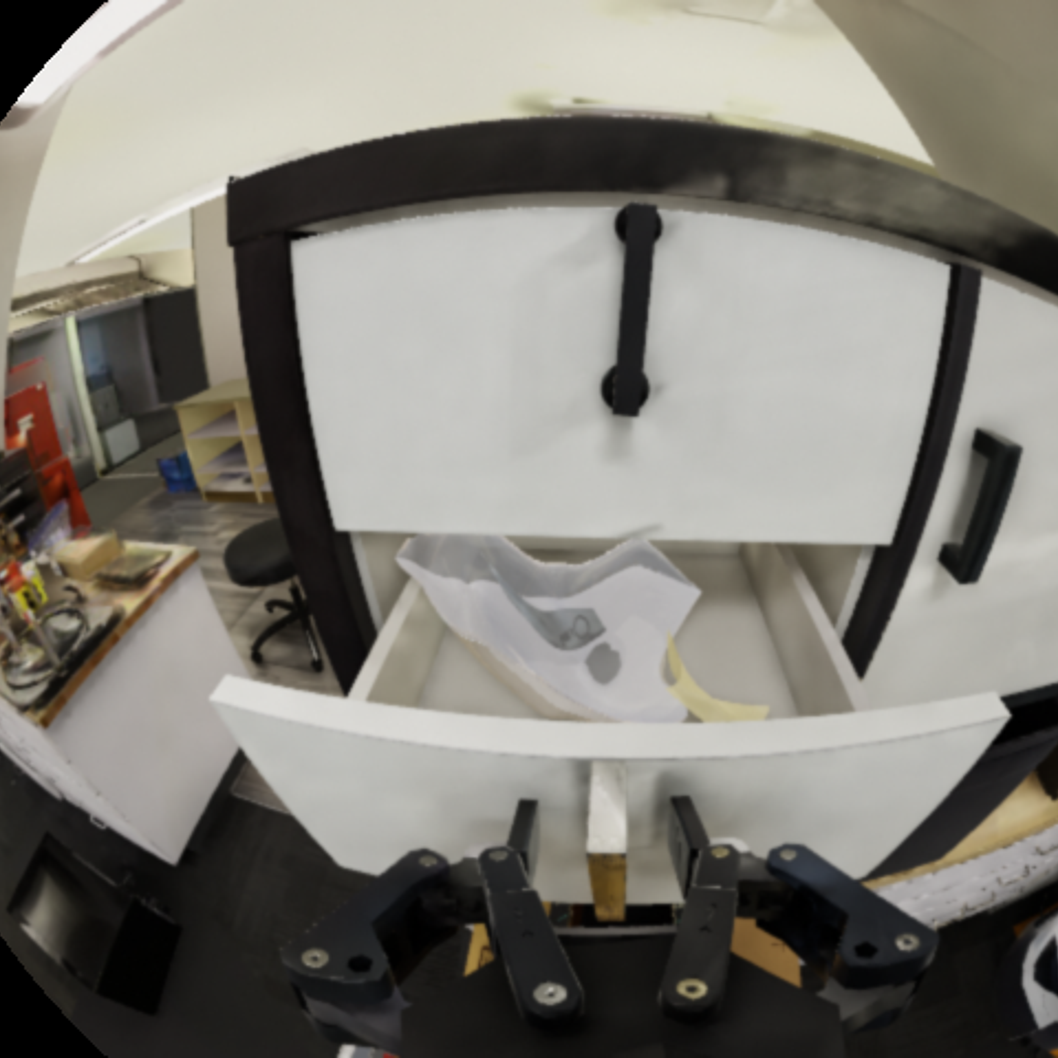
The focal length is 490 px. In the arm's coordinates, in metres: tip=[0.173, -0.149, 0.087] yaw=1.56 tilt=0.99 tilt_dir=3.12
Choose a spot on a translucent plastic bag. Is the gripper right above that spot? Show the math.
Translucent plastic bag: pixel (631, 613)
Where the gripper would land: (600, 858)
Error right in the image ≈ 0.029 m
Error up in the image ≈ 0.211 m
Image right, in the arm's axes = (cos(yaw), sin(yaw)) = (cos(1.56), sin(1.56)) = (0.011, 1.000)
Image up, in the arm's axes = (-sin(yaw), cos(yaw)) = (-1.000, 0.011)
Move = error right × image right + error up × image up = 0.029 × (0.011, 1.000) + 0.211 × (-1.000, 0.011) = (-0.211, 0.031) m
New position = tip + move = (0.173, -0.149) + (-0.211, 0.031) = (-0.038, -0.118) m
Length of the move = √((-0.211)² + 0.031²) = 0.213 m
Lined up (within 0.02 m)? 0.213 ≥ 0.02, so no
